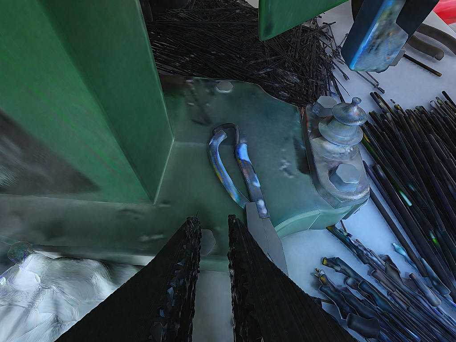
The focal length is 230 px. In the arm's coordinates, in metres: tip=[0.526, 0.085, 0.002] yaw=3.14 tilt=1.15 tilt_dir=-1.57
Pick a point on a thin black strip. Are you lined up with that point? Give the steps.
Thin black strip: pixel (452, 215)
Going straight down, the gripper lands at: (215, 244)
Offset right in the picture ~ 0.138 m
Offset up in the picture ~ 0.016 m
Picture right, in the arm's axes = (cos(yaw), sin(yaw)) = (cos(3.14), sin(3.14)) = (-1.000, 0.002)
Picture up, in the arm's axes = (-sin(yaw), cos(yaw)) = (-0.002, -1.000)
Move = offset right * picture right + offset up * picture up = 0.138 * (-1.000, 0.002) + 0.016 * (-0.002, -1.000) = (-0.138, -0.016) m
New position = tip + move = (0.526, 0.085) + (-0.138, -0.016) = (0.388, 0.069) m
Distance to move = sqrt((-0.138)**2 + (-0.016)**2) = 0.139 m
Lined up (within 0.02 m)? 0.139 >= 0.02, so no
